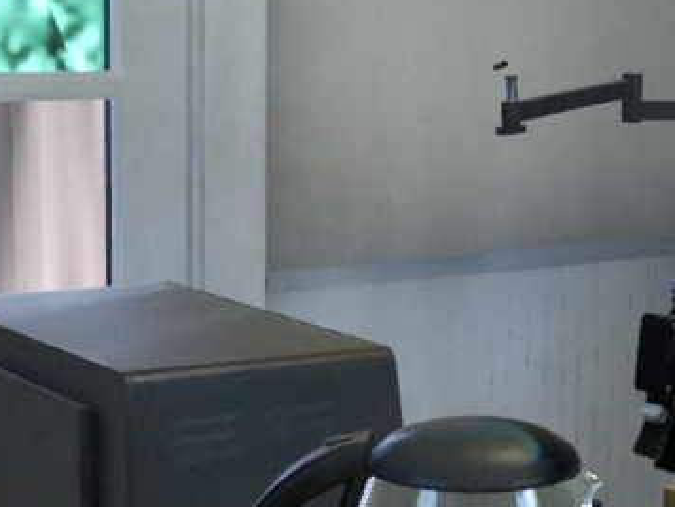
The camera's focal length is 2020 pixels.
<question>Is it the case that the spot at pixel [182, 46] is closer to the camera than the spot at pixel [99, 359]?</question>
<answer>No.</answer>
<question>Let me know the depth of the spot at pixel [118, 103]. [cm] Answer in a sentence.</question>
<answer>It's 301 cm away.</answer>
<question>How far is the spot at pixel [427, 287] from me, looking through this camera (cm)? Tell me briefly.</question>
<answer>336 cm or so.</answer>
